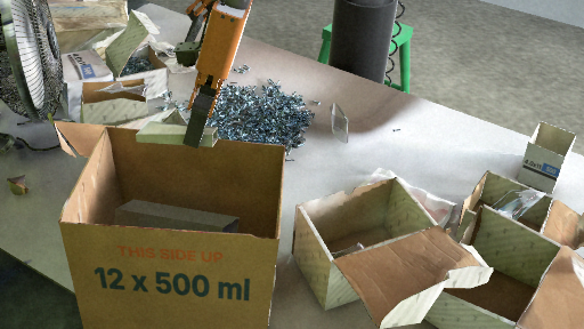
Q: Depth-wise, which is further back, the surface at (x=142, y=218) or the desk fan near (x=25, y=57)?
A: the desk fan near (x=25, y=57)
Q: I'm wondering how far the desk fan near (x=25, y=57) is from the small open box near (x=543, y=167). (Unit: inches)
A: approximately 39 inches
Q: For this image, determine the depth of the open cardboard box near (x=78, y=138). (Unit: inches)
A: approximately 41 inches
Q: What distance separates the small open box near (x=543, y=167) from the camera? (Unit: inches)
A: approximately 47 inches
